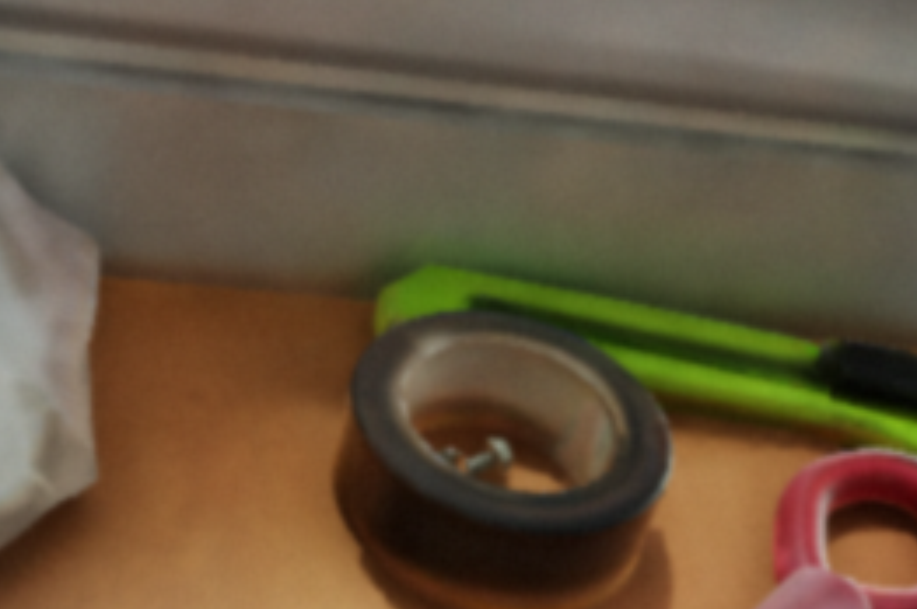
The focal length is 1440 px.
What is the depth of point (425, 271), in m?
0.314
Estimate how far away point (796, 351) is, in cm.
31.5
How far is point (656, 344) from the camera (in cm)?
30.5
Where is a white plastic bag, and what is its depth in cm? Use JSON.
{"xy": [22, 299], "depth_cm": 27.3}
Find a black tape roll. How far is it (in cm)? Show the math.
Location: (593, 523)
Edge pixels: (343, 413), (654, 517)
Apparent size = sqrt((654 - 343)^2 + (517 - 413)^2) = 328 px
Real size: about 5.6 cm
Depth = focal length * real size / apparent size = 1440 * 5.6 / 328 = 24.6 cm
